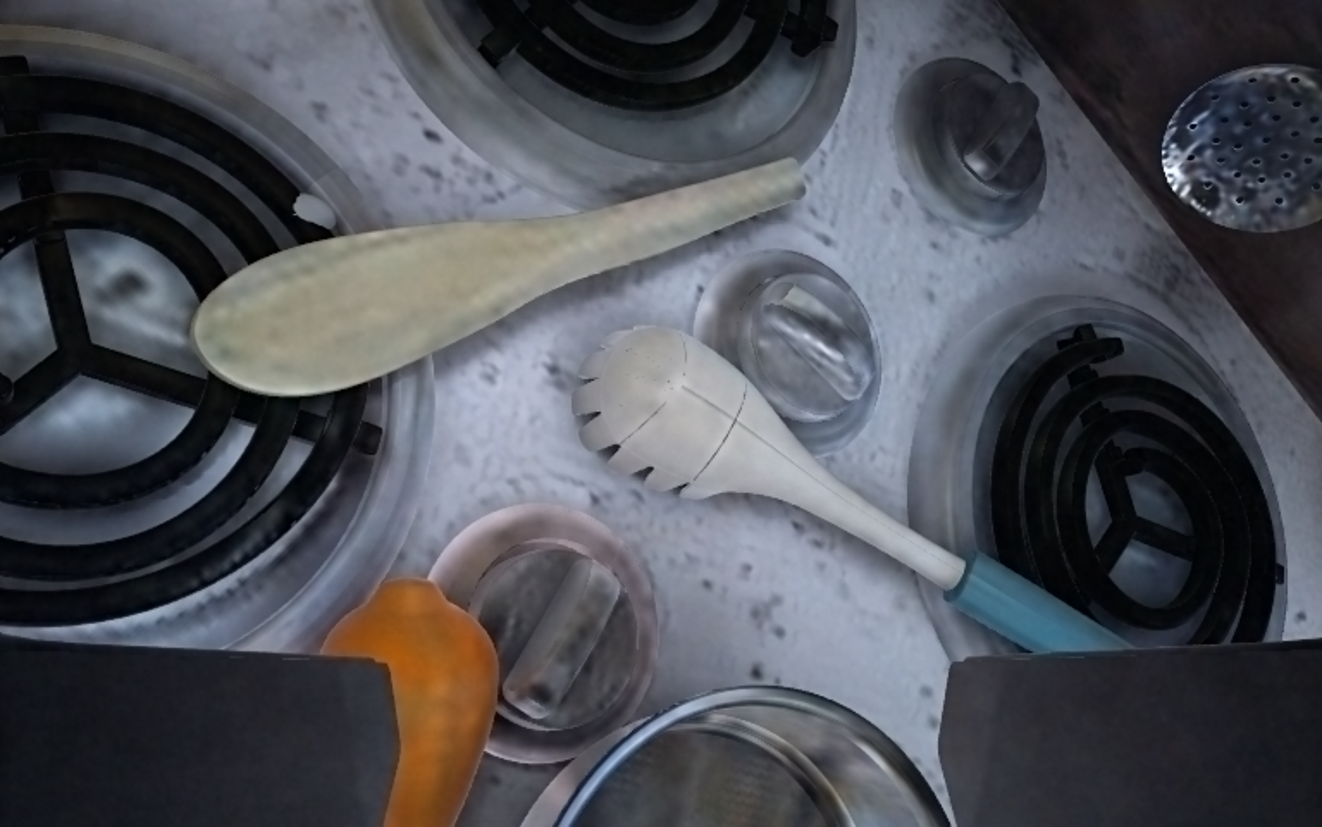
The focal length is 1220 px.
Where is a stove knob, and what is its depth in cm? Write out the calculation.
Location: (574, 653)
Edge pixels: (534, 551), (583, 724)
Apparent span = sqrt((583 - 534)^2 + (724 - 551)^2) = 180 px
Physical span ≈ 3.6 cm
Depth = focal length * physical span / apparent span = 1220 * 3.6 / 180 = 24.4 cm
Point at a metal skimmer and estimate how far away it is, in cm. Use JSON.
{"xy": [1295, 197], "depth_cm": 34.1}
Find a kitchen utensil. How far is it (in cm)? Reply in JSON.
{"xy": [656, 393], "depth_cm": 26.1}
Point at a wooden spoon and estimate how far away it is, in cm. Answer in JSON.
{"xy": [253, 329], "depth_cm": 22.3}
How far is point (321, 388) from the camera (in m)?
0.227
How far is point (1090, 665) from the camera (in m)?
0.080
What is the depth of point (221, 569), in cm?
21.6
